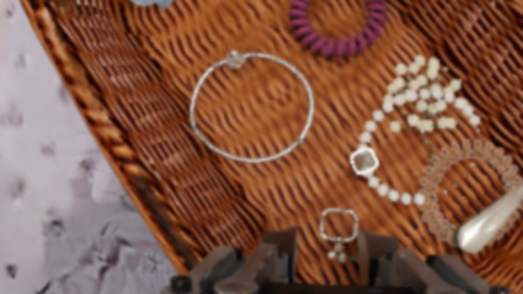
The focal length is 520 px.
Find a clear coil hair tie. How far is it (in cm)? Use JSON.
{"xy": [431, 214], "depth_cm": 25.2}
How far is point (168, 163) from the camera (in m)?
0.224
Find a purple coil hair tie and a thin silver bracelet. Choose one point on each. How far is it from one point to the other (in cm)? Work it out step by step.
Purple coil hair tie: pixel (379, 6), depth ≈ 25.5 cm
Thin silver bracelet: pixel (241, 59), depth ≈ 25.8 cm
Gap in the image plane ≈ 7.6 cm
Depth gap = 25.8 − 25.5 = 0.3 cm
Distance = √(gap in the image plane² + depth gap²) = √(7.6² + 0.3²) = 7.6 cm
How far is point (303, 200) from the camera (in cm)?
25.7
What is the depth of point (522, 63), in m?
0.222
